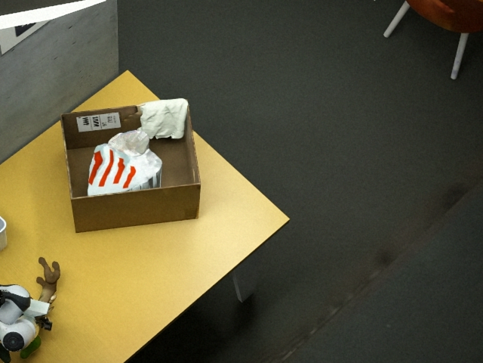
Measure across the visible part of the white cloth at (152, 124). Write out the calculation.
Actual size ≈ 32.1 cm
Edge pixels: (108, 144), (187, 109)
Apparent size = sqrt((187 - 108)^2 + (144 - 109)^2) = 86 px
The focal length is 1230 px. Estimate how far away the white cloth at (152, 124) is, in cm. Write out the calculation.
Distance from the camera = focal length * actual size / apparent size = 1230 * 32.1 / 86 = 459.1 cm
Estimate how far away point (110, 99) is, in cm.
487.1
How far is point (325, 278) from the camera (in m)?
5.395
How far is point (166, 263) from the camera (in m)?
4.541
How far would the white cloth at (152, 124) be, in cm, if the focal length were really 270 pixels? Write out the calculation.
Distance from the camera = focal length * actual size / apparent size = 270 * 32.1 / 86 = 100.8 cm
